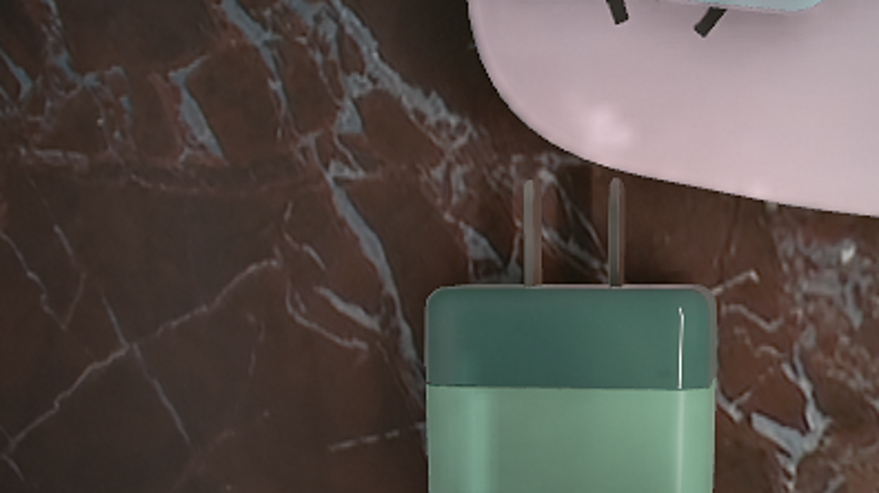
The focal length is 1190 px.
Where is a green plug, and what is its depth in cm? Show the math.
Pixel: (556, 380)
Endpoints: (428, 469), (711, 469)
Size in the image = 711 − 428 = 283 px
True size ≈ 4.1 cm
Depth = focal length × true size ÷ size in the image = 1190 × 4.1 ÷ 283 = 17.2 cm
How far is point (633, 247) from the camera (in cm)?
18.9
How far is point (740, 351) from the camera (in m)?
0.19
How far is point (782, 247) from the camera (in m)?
0.18
